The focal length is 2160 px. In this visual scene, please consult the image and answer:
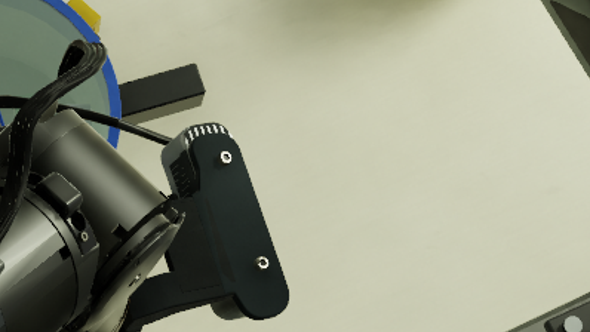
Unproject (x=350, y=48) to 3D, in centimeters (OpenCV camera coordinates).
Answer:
(2.8, -5.9, 108.6)

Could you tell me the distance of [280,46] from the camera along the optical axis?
1.082 metres

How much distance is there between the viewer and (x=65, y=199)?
0.688m

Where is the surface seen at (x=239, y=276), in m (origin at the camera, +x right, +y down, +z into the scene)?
(-0.022, 0.043, 0.842)

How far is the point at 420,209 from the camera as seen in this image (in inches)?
42.00

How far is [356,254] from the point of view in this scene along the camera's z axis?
1056mm

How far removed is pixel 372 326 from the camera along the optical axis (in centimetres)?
104.6

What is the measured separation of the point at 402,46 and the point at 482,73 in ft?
0.139

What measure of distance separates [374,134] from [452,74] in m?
0.052

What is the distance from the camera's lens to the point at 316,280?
1.049 meters

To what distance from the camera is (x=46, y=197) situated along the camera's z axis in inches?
27.26

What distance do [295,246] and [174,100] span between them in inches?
3.96

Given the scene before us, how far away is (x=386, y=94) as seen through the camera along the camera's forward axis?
1.082m

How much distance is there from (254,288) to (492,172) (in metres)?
0.264

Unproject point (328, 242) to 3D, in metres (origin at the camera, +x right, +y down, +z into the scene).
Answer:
(0.016, 0.037, 1.055)

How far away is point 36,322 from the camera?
67.4cm
